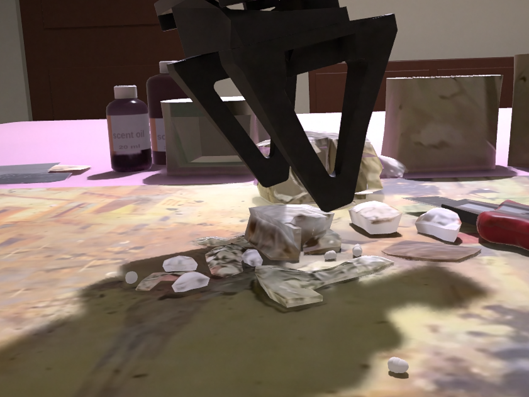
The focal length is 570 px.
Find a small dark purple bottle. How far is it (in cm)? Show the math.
Pixel: (127, 122)
Edges: (126, 98), (132, 171)
Size in pixels = √((132 - 126)² + (171 - 98)²) = 73 px
Physical size ≈ 6.4 cm
Distance from the camera = focal length × physical size / size in pixels = 570 × 6.4 / 73 = 50.0 cm
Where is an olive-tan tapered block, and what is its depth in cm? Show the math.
Pixel: (421, 132)
Edges: (384, 125), (498, 122)
Size in pixels = √((498 - 384)² + (125 - 122)²) = 114 px
Physical size ≈ 9.3 cm
Distance from the camera = focal length × physical size / size in pixels = 570 × 9.3 / 114 = 46.5 cm
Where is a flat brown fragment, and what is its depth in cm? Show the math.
Pixel: (411, 251)
Edges: (387, 247), (471, 256)
Size in pixels = √((471 - 387)² + (256 - 247)²) = 84 px
Physical size ≈ 3.7 cm
Distance from the camera = focal length × physical size / size in pixels = 570 × 3.7 / 84 = 25.1 cm
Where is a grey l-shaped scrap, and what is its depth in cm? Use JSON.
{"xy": [282, 289], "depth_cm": 20.2}
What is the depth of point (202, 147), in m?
0.537
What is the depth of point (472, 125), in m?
0.449
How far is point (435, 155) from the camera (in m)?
0.452
